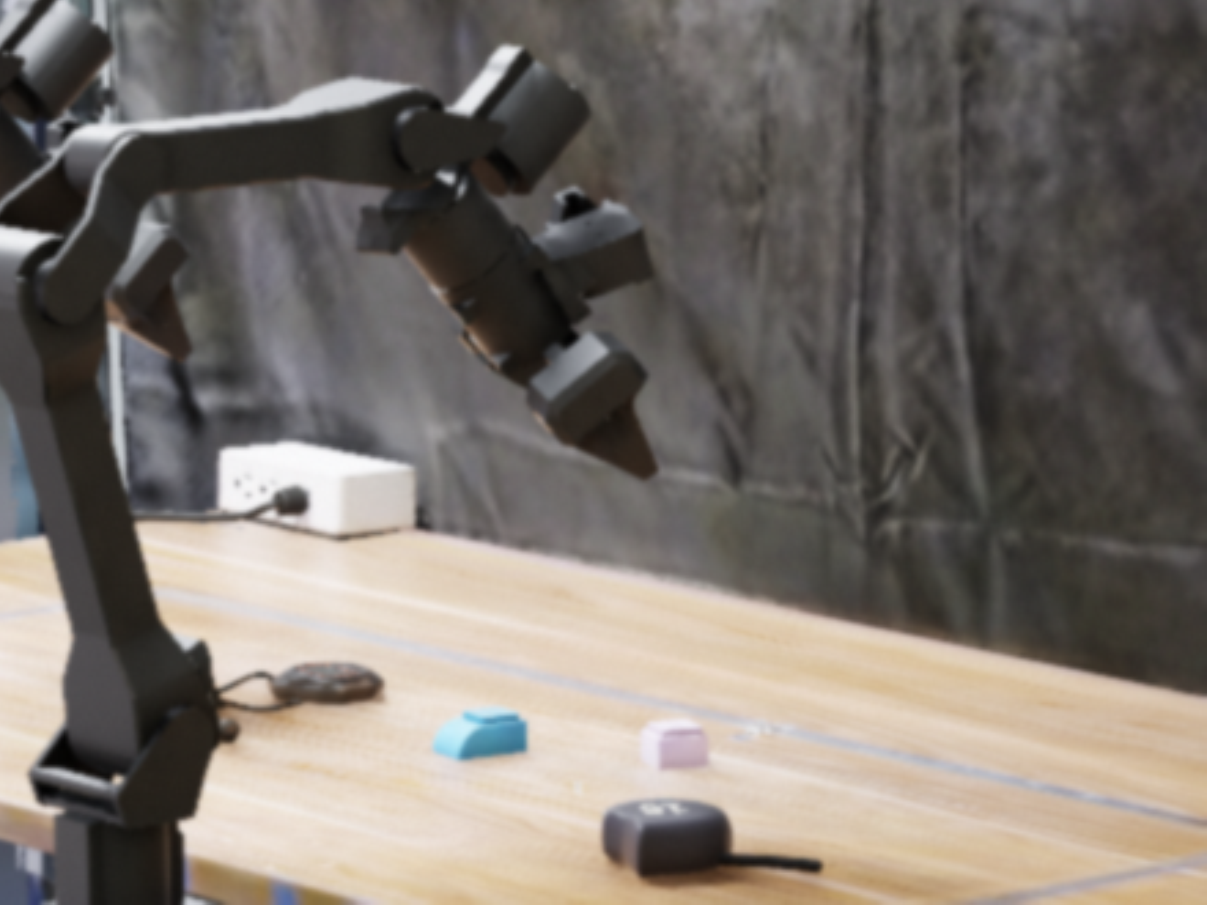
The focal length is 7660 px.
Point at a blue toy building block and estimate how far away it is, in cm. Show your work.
Position in the image: (481, 741)
Endpoints: (436, 733), (526, 733)
Apparent size = 526 - 436 = 90 px
Actual size ~ 5.4 cm
Distance from the camera = focal length * actual size / apparent size = 7660 * 5.4 / 90 = 459.6 cm
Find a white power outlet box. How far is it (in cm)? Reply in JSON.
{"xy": [385, 500], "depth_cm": 533.0}
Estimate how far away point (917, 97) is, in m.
4.911
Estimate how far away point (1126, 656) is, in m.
4.806
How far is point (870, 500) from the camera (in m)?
4.968
